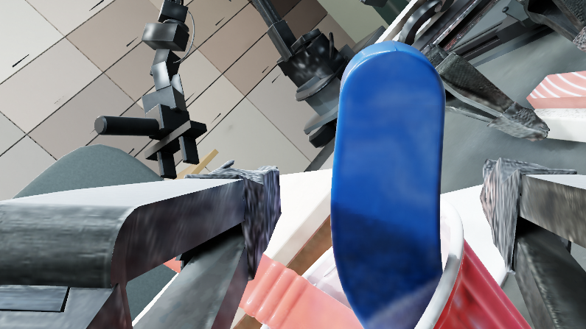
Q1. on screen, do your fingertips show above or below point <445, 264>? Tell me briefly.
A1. The fingertips appear above point <445, 264> in the image.

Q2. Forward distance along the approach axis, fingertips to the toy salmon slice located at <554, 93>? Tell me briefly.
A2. Looks like 22.7 centimetres.

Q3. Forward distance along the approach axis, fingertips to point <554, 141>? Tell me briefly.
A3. Looks like 23.7 centimetres.

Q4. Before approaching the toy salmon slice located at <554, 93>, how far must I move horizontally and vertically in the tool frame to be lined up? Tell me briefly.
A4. You'd move 11.6 centimetres to the right and 4.9 centimetres down.

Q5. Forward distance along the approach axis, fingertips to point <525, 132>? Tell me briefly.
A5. Looks like 20.7 centimetres.

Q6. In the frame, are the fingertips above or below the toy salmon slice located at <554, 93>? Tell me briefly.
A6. The fingertips appear below the toy salmon slice located at <554, 93> in the frame.

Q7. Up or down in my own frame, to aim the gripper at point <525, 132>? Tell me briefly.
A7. Move down.

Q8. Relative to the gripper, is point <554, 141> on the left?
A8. No.

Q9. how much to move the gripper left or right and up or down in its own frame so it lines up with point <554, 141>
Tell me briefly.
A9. It's 12.3 centimetres to the right and 8.7 centimetres down.

